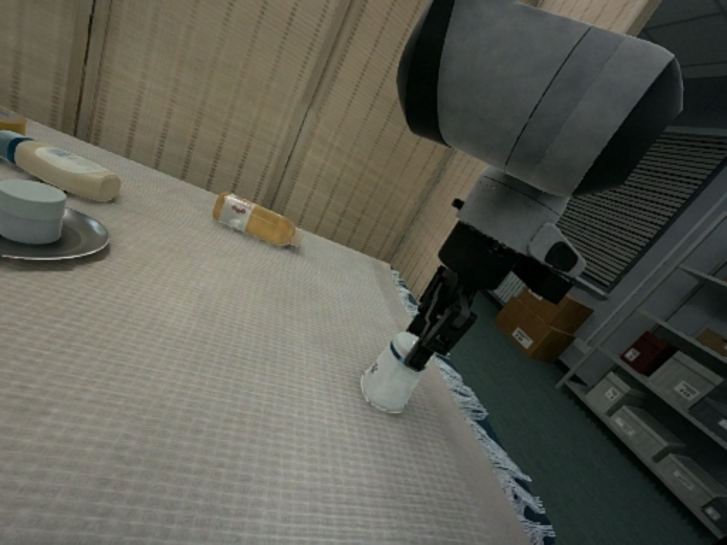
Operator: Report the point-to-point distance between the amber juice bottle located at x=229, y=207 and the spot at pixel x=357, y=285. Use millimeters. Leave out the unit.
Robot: 303
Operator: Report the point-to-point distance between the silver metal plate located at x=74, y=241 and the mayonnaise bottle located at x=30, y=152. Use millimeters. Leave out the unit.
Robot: 191
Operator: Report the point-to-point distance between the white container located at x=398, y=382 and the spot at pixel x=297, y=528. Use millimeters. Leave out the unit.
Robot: 175
